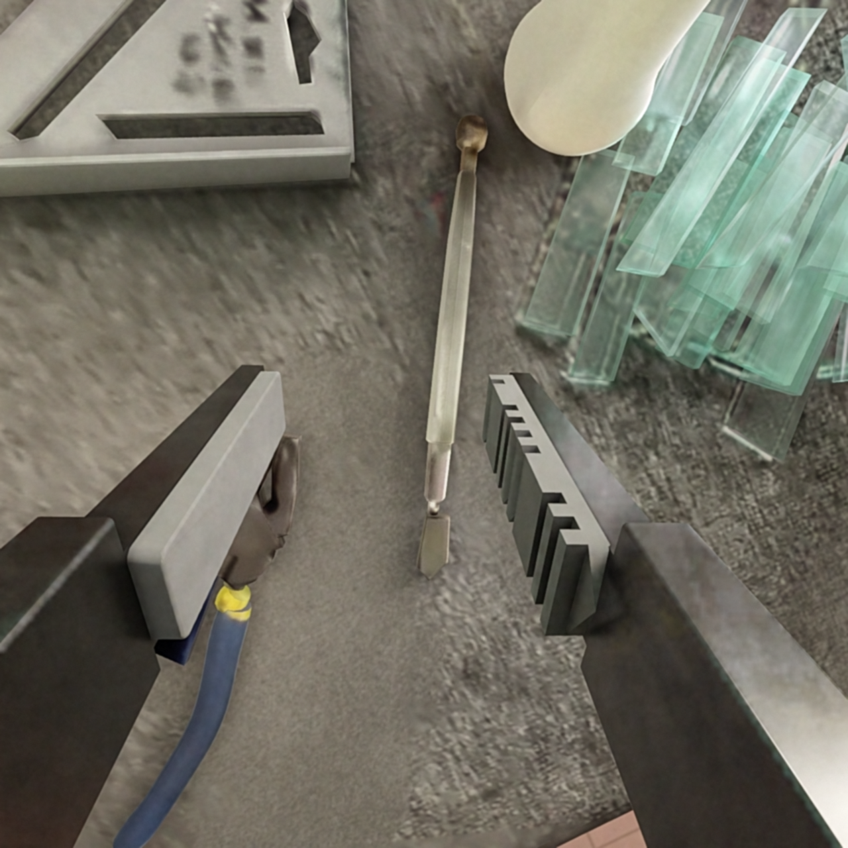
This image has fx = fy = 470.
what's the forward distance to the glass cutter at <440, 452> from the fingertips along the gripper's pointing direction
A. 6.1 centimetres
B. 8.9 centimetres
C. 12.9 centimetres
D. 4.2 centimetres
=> B
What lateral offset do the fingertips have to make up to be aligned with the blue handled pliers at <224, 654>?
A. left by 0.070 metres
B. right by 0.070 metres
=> A
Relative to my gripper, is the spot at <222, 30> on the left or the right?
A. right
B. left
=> B
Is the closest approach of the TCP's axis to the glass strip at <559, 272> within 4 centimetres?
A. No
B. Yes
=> A
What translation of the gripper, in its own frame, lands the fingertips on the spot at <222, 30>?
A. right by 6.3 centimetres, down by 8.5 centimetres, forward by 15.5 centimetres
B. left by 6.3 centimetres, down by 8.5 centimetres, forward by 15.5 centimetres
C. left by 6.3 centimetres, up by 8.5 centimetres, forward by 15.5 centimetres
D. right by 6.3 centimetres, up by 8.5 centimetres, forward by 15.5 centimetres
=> C
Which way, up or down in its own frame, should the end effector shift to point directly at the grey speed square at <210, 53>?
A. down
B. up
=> B
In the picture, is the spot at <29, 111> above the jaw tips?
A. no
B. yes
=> B
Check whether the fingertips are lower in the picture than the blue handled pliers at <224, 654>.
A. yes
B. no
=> B
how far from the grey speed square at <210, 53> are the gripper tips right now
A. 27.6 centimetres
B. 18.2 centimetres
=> B
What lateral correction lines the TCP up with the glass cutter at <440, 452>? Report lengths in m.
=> Right by 0.017 metres.
